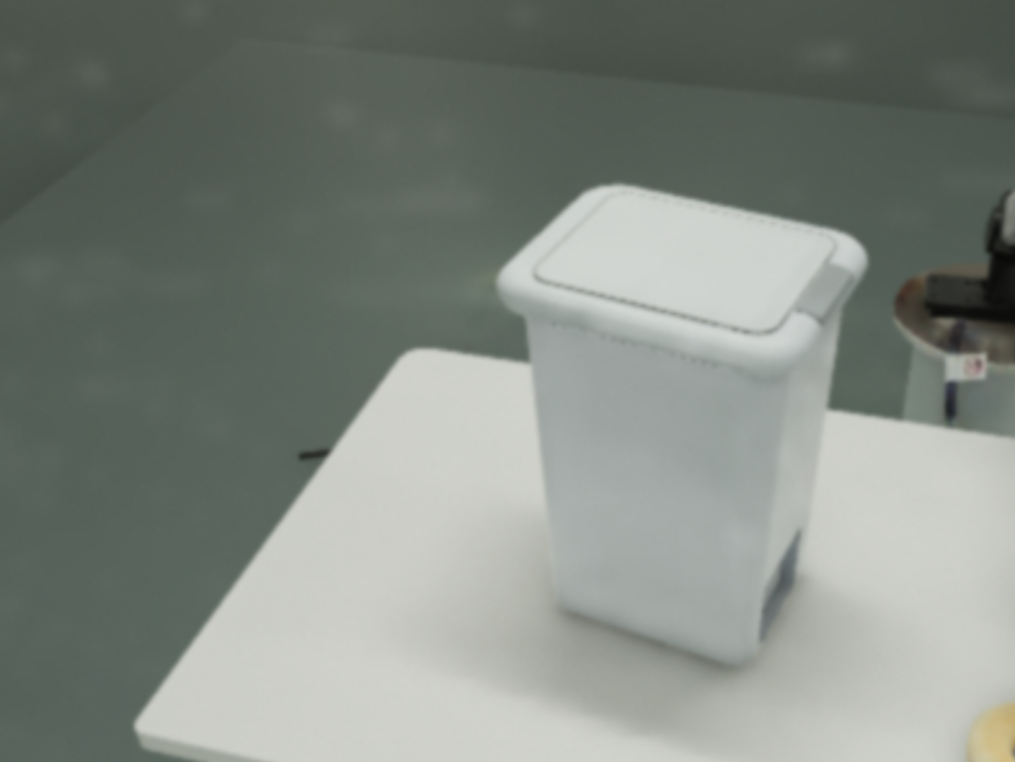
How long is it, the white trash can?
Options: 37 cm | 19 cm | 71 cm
37 cm
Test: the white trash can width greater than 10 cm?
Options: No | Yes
Yes
